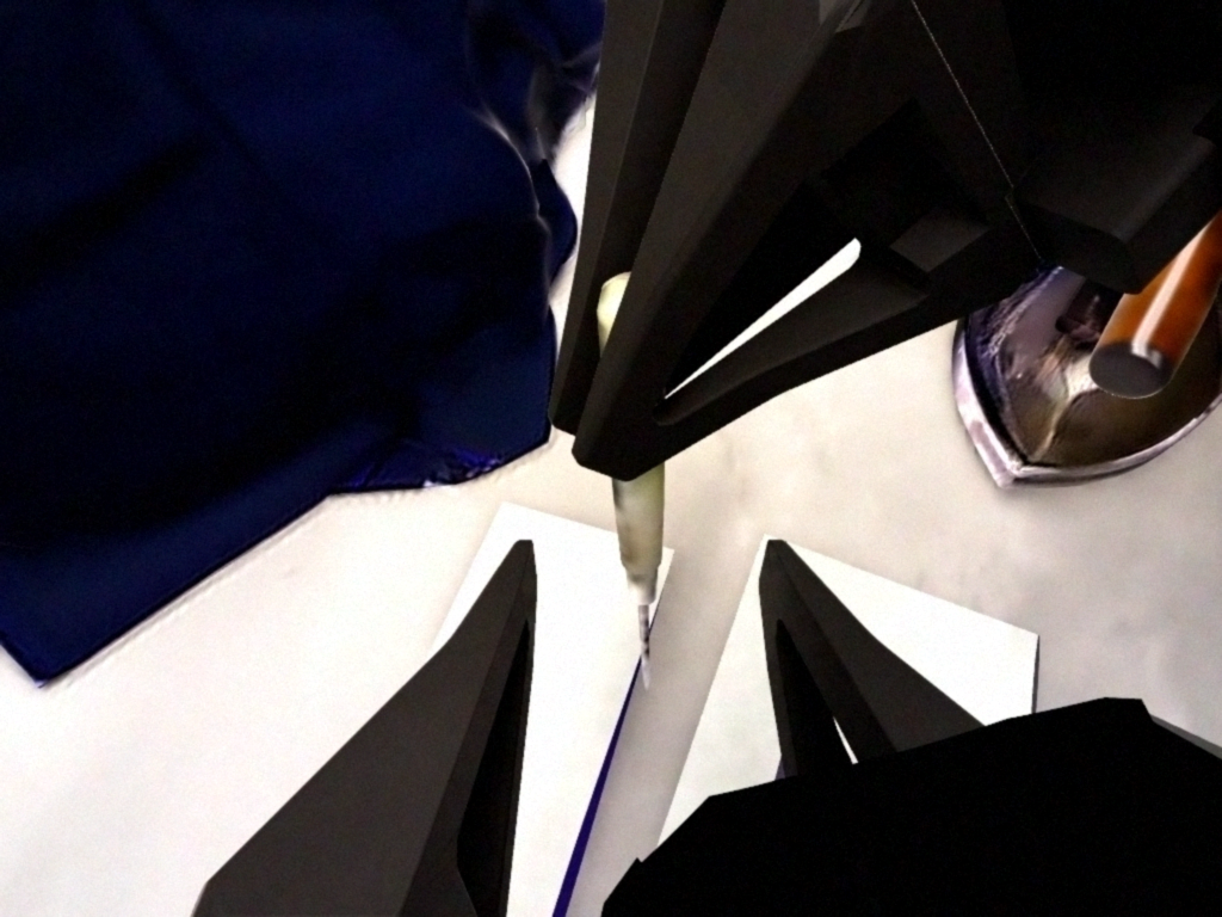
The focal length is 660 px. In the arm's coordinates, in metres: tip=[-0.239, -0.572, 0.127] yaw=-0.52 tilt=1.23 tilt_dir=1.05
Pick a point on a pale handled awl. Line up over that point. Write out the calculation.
Pale handled awl: pixel (639, 555)
Where the gripper would land: (628, 722)
Gap right in the image: about -0.001 m
Gap up in the image: about 0.008 m
Image right, in the arm's axes = (cos(yaw), sin(yaw)) = (cos(-0.52), sin(-0.52)) = (0.868, -0.497)
Image up, in the arm's axes = (-sin(yaw), cos(yaw)) = (0.497, 0.868)
Move = gap right * image right + gap up * image up = -0.001 * (0.868, -0.497) + 0.008 * (0.497, 0.868) = (0.003, 0.007) m
Target = tip + move = (-0.239, -0.572) + (0.003, 0.007) = (-0.236, -0.565) m
Length of the move = sqrt(0.003^2 + 0.007^2) = 0.008 m
Lined up before the move (within 0.02 m)? 0.008 < 0.02, so yes
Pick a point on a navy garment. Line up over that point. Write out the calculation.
Navy garment: pixel (143, 580)
Where the gripper would land: (628, 722)
Gap right in the image: about -0.245 m
Gap up in the image: about 0.067 m
Image right, in the arm's axes = (cos(yaw), sin(yaw)) = (cos(-0.52), sin(-0.52)) = (0.868, -0.497)
Image up, in the arm's axes = (-sin(yaw), cos(yaw)) = (0.497, 0.868)
Move = gap right * image right + gap up * image up = -0.245 * (0.868, -0.497) + 0.067 * (0.497, 0.868) = (-0.179, 0.180) m
Target = tip + move = (-0.239, -0.572) + (-0.179, 0.180) = (-0.418, -0.392) m
Length of the move = sqrt((-0.179)^2 + 0.180^2) = 0.254 m
Lined up before the move (within 0.02 m)? 0.254 >= 0.02, so no
